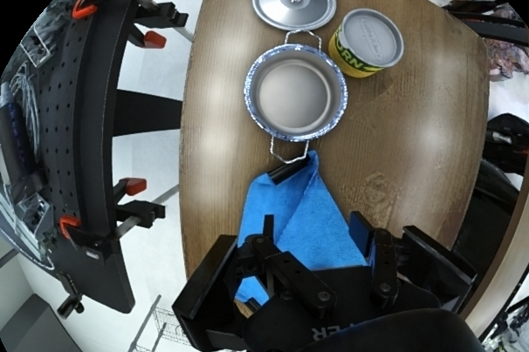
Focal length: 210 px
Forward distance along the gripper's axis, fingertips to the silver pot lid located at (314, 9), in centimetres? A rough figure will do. 8 centimetres
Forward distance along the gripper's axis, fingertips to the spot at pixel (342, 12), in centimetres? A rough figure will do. 9 centimetres
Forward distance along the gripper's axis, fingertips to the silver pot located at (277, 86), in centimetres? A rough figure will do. 8 centimetres
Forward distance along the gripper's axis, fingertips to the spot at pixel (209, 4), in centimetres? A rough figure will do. 9 centimetres
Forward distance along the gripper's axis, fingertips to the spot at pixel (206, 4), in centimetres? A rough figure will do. 9 centimetres
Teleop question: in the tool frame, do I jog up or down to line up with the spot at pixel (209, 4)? up
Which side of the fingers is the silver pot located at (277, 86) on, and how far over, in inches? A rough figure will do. left: 1 inch
